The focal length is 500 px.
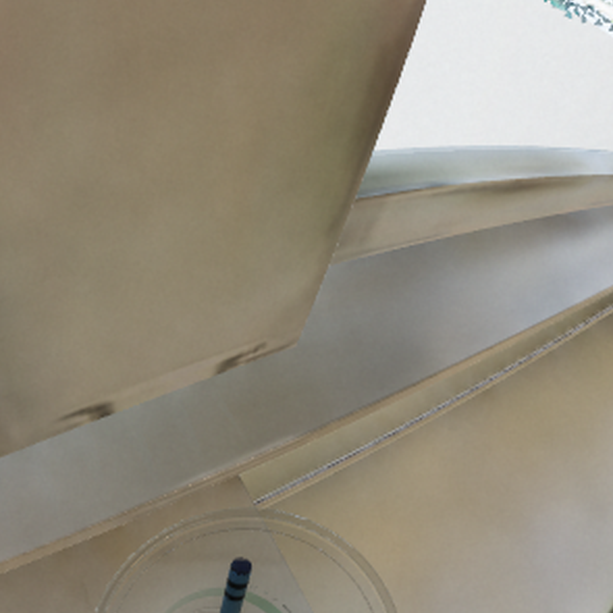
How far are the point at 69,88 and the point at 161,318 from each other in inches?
3.52

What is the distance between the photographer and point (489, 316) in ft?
0.956

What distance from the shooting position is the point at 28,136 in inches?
3.45

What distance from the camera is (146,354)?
17.0 centimetres

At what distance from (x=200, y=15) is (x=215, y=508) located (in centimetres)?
22.7

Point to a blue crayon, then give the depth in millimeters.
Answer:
[233,603], 154 millimeters

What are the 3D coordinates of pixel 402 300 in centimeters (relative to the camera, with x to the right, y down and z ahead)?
(5.3, -0.5, 27.7)

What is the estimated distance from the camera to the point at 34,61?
7.7 centimetres

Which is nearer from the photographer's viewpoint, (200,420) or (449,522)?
(200,420)

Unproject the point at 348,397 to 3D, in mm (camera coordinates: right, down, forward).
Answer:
(19, 41, 223)

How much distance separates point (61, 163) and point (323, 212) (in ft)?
0.299

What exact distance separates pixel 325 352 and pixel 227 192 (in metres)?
0.118

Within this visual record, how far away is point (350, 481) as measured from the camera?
505 millimetres

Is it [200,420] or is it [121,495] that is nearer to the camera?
[121,495]

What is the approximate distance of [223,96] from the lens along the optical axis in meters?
0.111

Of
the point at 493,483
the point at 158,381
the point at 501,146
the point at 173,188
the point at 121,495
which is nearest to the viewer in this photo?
the point at 173,188

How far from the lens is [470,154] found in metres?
0.314

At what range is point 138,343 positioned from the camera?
0.163 meters
